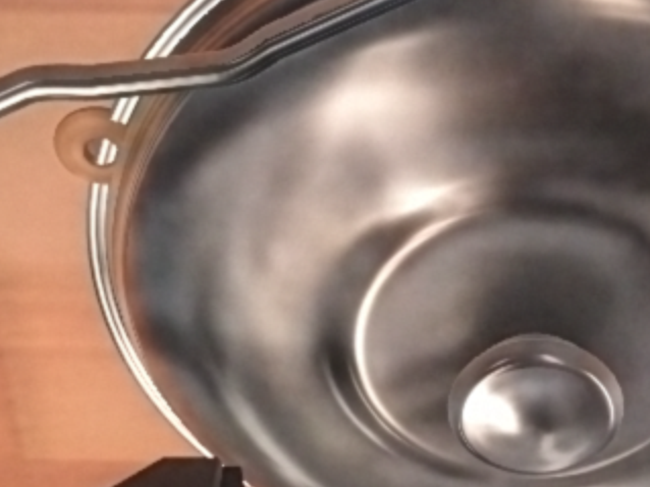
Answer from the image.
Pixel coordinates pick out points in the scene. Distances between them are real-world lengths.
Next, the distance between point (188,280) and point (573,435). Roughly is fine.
4 centimeters.
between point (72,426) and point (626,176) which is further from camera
Point (72,426).
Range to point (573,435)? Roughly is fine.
15 centimeters.
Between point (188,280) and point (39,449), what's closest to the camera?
Point (188,280).
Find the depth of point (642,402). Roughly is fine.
16 centimeters.
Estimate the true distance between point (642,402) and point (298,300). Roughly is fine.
4 centimeters.
